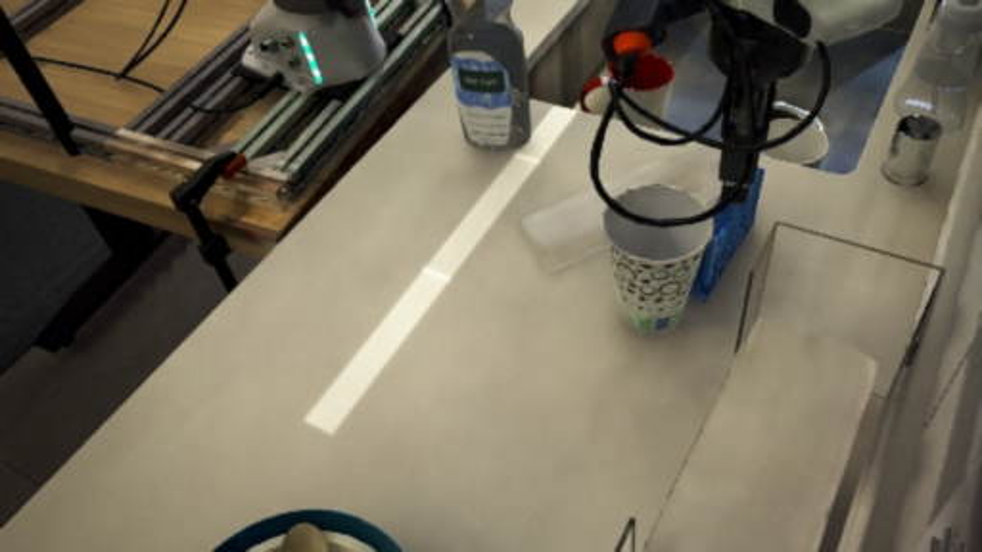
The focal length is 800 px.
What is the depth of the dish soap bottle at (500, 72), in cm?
84.3
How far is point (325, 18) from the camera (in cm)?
109.0
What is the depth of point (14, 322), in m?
2.023
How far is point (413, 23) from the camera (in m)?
1.255
